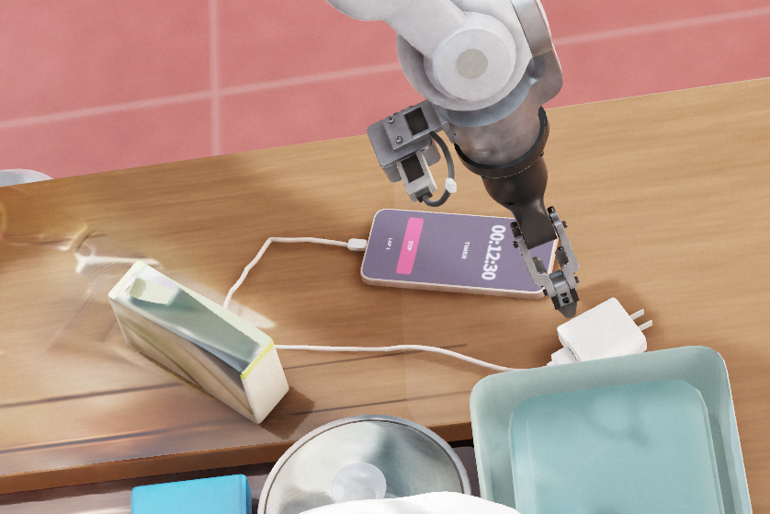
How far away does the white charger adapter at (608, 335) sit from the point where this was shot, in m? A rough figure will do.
2.0
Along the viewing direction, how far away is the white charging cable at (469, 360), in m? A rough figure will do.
2.0
